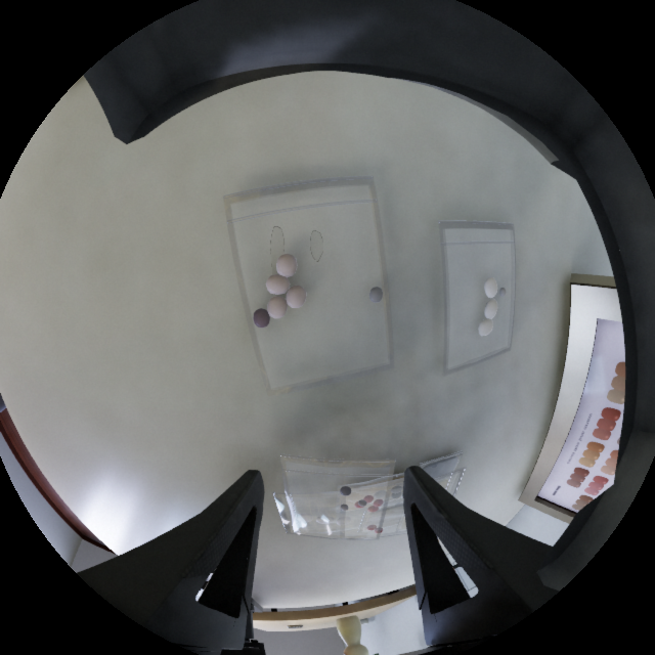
How far in the gripper's pointing direction does the point at <578, 437> lie beyond the fingertips?
A. 1.0 inches B. 1.8 inches C. 0.5 inches
C.
Which side would I find the point at <578, 437> on relative to my fingers, left or right?
A. left B. right
B.
How big is the sideways gap from the hand to the point at <585, 406>, and which way?
A. right: 7.6 inches B. left: 7.6 inches
A.
In the gripper's own coordinates, how far up or down is the point at <578, 437> from its approach axis?
A. up: 1.4 inches B. down: 1.4 inches
B.
Please tell me how far I should go up or down in the gripper's own frame to center on the point at <551, 471>.
A. down: 3.8 inches B. up: 3.8 inches
A.
